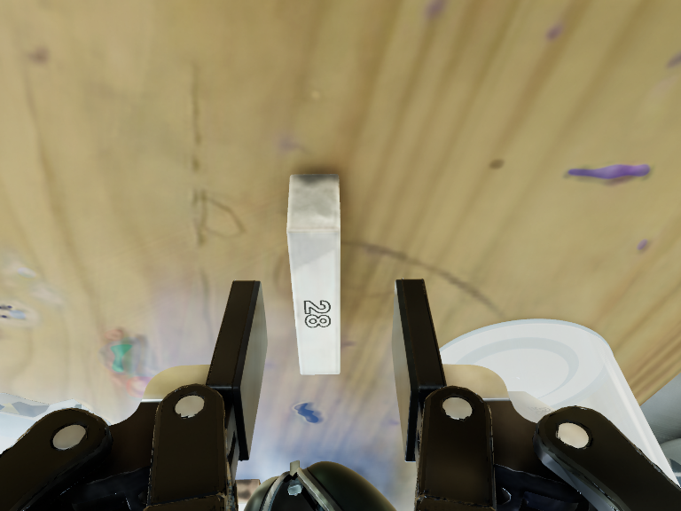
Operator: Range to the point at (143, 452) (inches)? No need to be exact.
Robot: approx. 4 inches
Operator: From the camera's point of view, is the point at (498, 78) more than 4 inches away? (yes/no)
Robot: yes
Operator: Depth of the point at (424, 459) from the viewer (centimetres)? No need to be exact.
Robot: approx. 9 centimetres
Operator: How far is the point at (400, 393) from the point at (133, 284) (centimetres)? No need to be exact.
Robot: approx. 12 centimetres
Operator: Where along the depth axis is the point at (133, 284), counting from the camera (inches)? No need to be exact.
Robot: approx. 8 inches
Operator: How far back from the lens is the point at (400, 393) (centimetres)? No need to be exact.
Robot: approx. 13 centimetres
